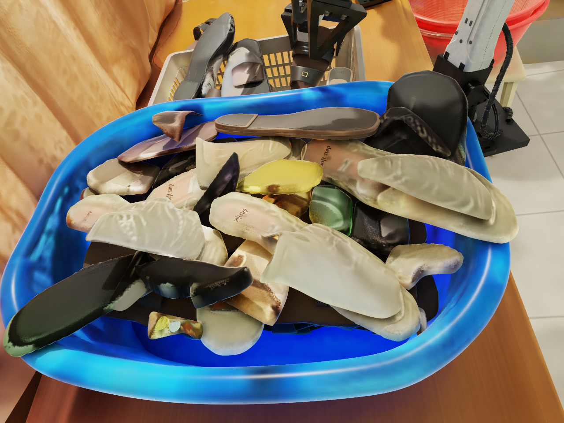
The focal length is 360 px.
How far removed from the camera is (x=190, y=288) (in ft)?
1.22

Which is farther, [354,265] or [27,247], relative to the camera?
[27,247]

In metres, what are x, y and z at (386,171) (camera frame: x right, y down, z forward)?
(0.108, -0.042, 0.374)

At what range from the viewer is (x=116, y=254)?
0.52 m

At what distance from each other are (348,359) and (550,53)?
7.016ft

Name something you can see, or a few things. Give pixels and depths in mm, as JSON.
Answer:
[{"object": "cream mule", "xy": [439, 202], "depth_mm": 360}, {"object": "upturned sandal", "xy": [358, 123], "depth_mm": 463}, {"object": "black shoe", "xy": [157, 276], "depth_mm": 399}, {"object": "flat shoe", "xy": [219, 42], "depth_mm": 772}]

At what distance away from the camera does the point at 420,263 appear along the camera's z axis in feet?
1.26

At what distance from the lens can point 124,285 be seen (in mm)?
420

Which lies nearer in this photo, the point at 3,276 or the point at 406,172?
the point at 406,172

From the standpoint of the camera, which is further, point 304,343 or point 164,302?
point 304,343

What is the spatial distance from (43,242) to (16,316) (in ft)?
0.39

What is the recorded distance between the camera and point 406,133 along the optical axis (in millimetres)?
461

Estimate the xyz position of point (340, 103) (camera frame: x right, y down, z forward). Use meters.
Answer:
(0.088, -0.162, 0.540)

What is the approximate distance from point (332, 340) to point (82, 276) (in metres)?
0.36

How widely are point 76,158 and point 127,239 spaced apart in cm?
24.3

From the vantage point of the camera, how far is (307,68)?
0.74 m

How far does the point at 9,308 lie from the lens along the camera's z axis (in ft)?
1.42

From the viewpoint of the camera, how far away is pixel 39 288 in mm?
480
